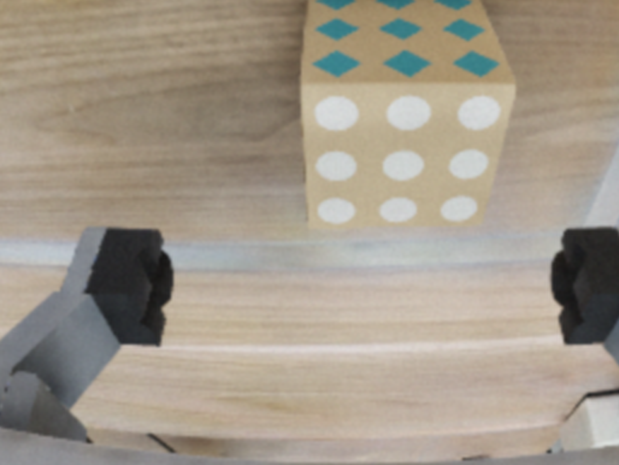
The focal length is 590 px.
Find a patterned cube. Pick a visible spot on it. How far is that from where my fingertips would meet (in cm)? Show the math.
Where the fingertips would meet: pixel (362, 245), depth ≈ 11.3 cm
Patterned cube: pixel (425, 112), depth ≈ 15.3 cm
Forward = object depth - fingertip depth = 15.3 - 11.3 = 4.0 cm
Right of the fingertips ≈ 1.7 cm
Down from the fingertips ≈ -2.9 cm
Straight-line distance = sqrt(forward^2 + right^2 + down^2) = sqrt(4.0^2 + 1.7^2 + (-2.9)^2) = 5.2 cm
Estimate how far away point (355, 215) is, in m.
0.181
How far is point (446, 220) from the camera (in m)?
0.184
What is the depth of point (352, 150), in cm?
16.2
